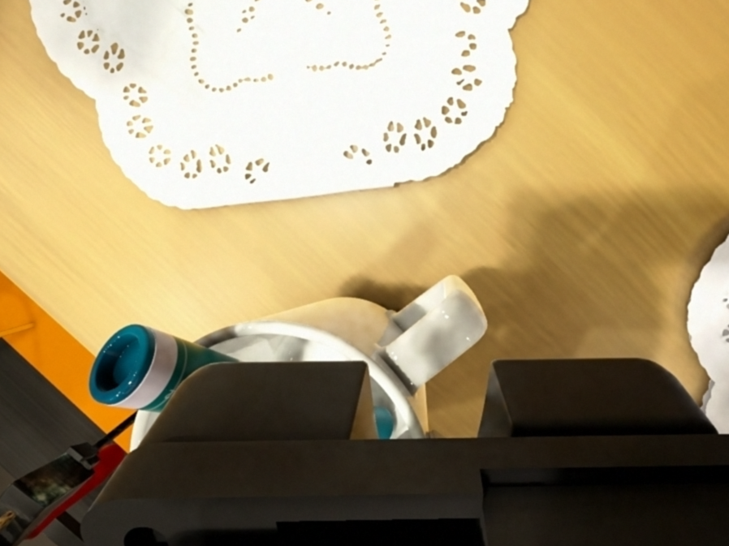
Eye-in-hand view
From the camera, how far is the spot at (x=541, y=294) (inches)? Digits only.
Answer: 8.1
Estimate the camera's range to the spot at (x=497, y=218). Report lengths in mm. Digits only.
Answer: 203
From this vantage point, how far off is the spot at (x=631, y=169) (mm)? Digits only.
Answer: 184
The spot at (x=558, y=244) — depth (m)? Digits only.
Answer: 0.199
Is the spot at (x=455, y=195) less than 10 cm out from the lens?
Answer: No.
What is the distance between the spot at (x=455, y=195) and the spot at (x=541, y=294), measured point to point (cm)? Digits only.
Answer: 6.5
